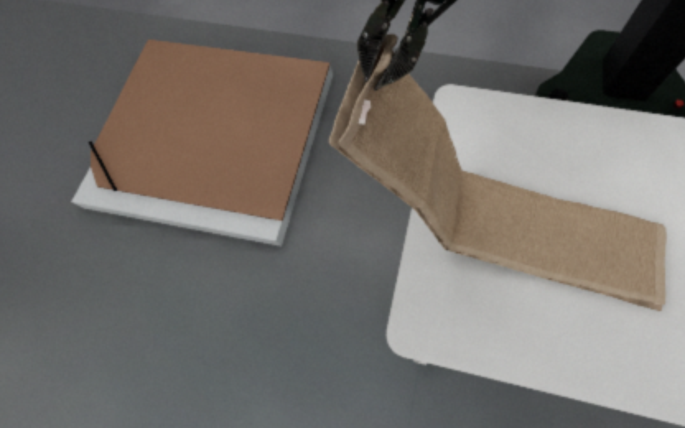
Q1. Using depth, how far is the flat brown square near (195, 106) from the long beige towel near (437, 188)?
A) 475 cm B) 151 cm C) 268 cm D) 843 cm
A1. B)

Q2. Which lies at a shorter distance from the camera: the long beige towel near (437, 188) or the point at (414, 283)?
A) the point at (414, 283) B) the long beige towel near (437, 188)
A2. B)

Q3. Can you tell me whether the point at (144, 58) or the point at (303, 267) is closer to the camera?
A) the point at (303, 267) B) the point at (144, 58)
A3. A)

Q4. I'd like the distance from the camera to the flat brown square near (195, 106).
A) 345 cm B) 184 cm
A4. B)

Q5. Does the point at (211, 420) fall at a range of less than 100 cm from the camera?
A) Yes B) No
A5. B)

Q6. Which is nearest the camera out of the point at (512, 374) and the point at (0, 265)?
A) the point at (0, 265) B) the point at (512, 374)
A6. B)

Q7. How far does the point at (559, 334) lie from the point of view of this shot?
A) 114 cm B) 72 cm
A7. B)

